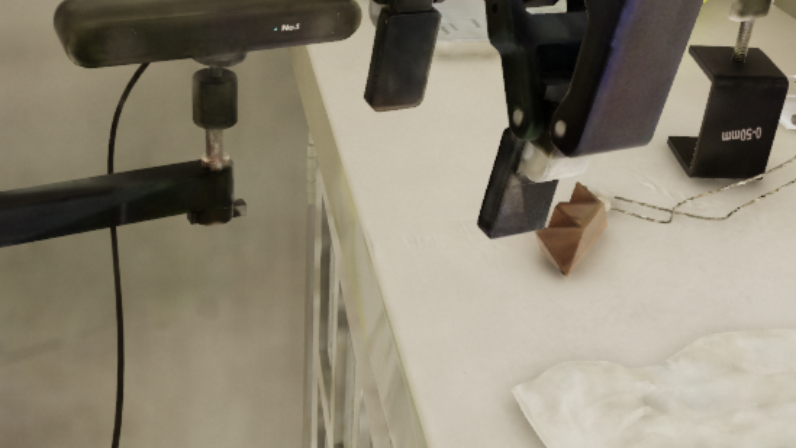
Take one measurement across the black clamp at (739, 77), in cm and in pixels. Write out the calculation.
True size ~ 5.3 cm
Edge pixels: (700, 69), (788, 89)
Size in the image = sqrt((788 - 700)**2 + (89 - 69)**2) = 90 px
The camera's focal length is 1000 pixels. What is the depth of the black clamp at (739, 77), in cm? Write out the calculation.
Distance = focal length * true size / size in the image = 1000 * 5.3 / 90 = 58.9 cm
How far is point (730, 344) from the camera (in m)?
0.468
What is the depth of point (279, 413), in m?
1.141
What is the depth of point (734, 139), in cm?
61.2
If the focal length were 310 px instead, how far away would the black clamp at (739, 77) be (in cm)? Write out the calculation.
Distance = focal length * true size / size in the image = 310 * 5.3 / 90 = 18.3 cm
